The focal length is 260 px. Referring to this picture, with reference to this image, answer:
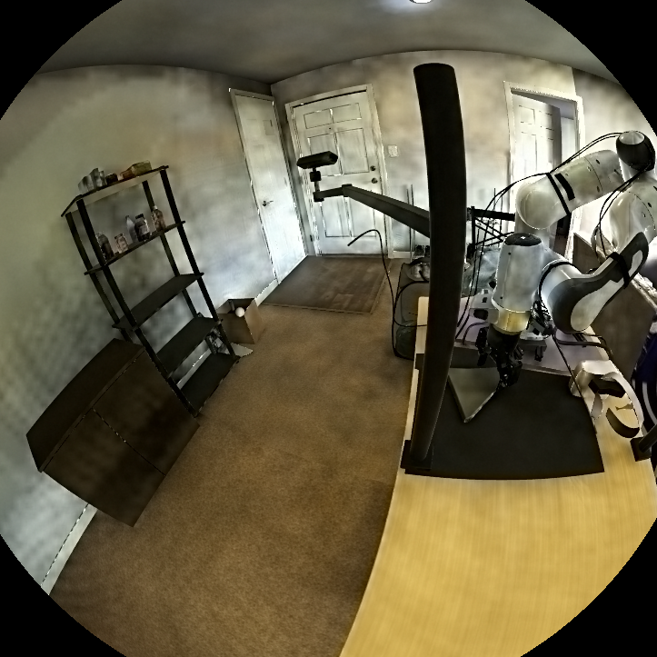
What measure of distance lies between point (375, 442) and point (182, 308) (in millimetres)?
1586

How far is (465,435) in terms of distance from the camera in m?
0.466

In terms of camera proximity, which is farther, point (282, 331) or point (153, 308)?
point (282, 331)

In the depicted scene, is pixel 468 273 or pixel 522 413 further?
pixel 468 273

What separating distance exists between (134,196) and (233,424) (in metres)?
1.587

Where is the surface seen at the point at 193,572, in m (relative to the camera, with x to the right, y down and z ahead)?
(-0.622, 1.139, 0.740)

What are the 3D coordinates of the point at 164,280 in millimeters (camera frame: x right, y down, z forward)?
(-1131, -331, 1559)

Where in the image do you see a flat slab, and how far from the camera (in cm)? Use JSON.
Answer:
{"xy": [472, 391], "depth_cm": 53.3}

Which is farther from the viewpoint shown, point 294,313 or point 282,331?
point 294,313

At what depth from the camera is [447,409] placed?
0.529m

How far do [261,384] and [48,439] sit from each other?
1360 millimetres

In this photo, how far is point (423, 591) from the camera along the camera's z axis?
24.6 centimetres

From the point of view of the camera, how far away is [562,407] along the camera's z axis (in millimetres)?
439

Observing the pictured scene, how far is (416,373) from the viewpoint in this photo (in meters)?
0.636

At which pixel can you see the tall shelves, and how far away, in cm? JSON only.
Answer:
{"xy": [180, 352], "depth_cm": 148.6}

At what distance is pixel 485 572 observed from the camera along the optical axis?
0.787 ft

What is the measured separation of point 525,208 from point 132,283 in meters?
1.889

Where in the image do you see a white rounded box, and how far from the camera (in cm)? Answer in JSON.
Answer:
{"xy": [594, 381], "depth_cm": 38.2}

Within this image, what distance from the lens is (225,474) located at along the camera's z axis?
3.939 feet

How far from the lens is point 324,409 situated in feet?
4.901
